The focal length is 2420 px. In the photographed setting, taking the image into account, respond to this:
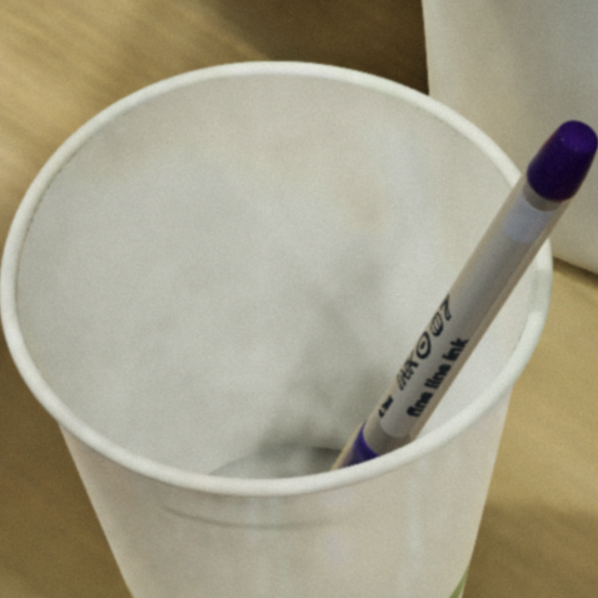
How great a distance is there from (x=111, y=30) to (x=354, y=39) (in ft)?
0.19

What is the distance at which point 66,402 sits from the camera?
422 mm

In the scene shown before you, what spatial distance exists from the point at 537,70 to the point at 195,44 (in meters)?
0.12

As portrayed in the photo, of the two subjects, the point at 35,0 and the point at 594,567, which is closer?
the point at 594,567

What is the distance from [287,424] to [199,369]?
2.8 centimetres

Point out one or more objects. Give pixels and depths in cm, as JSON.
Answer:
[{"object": "pen", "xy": [523, 217], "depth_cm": 37.0}]

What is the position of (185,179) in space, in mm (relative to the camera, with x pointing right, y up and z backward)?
(-20, 21, -433)

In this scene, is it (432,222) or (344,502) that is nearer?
(344,502)

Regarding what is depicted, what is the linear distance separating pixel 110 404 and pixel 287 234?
4.5 centimetres

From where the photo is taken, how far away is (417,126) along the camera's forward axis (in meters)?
0.42

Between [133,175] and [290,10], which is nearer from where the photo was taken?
[133,175]

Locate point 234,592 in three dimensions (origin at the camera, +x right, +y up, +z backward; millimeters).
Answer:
(-11, -49, -404)

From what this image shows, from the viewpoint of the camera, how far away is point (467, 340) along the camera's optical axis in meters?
0.39

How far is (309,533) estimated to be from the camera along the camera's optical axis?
15.12 inches

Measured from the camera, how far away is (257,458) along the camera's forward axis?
490 millimetres

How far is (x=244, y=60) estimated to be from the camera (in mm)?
567

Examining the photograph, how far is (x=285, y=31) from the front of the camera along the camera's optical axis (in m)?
0.57

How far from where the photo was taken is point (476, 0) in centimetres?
47.1
